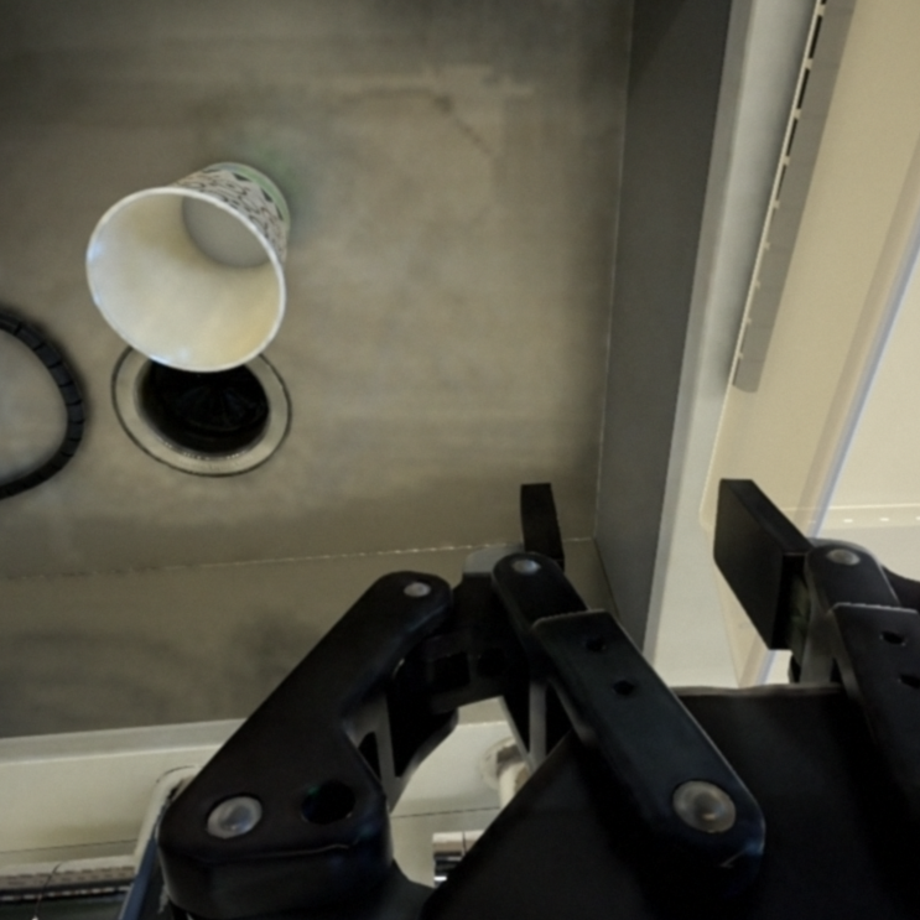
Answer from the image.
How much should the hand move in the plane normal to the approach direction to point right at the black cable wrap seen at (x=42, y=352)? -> left: 311 millimeters / down: 24 millimeters
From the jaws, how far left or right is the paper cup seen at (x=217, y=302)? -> left: 183 millimeters
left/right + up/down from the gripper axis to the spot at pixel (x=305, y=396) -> left: 158 millimeters / down: 63 millimeters
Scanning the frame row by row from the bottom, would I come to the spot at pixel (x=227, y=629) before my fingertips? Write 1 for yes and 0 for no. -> 1
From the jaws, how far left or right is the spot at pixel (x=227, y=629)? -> left: 215 millimeters
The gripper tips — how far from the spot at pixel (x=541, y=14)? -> about 324 millimeters
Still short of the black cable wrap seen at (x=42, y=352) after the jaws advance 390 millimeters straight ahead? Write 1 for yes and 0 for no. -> 0
